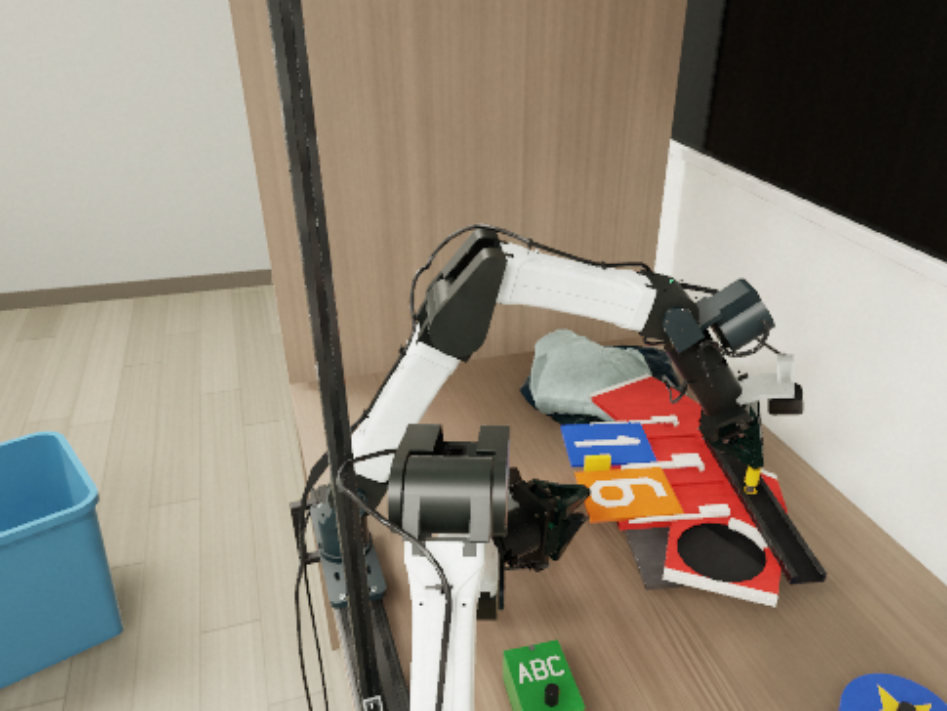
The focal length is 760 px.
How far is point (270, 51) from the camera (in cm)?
117.9
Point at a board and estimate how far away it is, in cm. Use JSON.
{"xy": [727, 557], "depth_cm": 93.4}
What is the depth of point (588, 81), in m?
1.38
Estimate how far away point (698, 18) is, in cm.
142.1
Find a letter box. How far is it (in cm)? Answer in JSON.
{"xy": [545, 684], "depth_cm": 83.8}
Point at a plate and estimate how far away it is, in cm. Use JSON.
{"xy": [614, 491], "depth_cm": 102.1}
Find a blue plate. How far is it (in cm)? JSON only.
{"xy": [596, 442], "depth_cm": 112.0}
